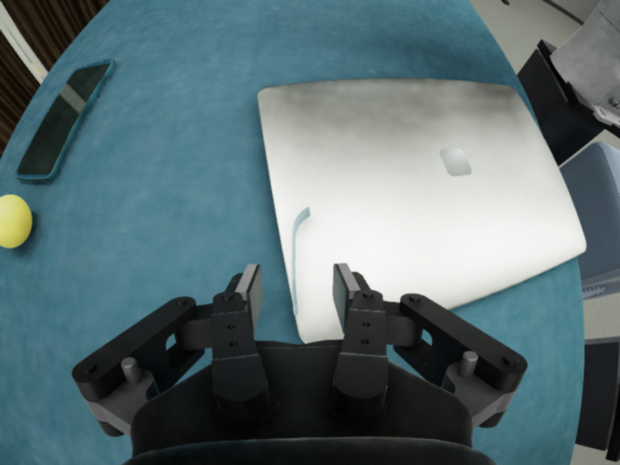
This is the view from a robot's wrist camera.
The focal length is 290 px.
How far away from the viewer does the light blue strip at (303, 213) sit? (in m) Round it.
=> 0.18m from the camera.
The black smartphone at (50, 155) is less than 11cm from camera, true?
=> nope
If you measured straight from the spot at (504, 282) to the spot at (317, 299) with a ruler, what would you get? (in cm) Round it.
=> Just about 15cm.
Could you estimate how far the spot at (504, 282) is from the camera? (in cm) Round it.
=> 19cm, roughly.
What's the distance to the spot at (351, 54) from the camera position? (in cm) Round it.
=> The camera is 27cm from the spot at (351, 54).
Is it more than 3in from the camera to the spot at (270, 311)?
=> yep
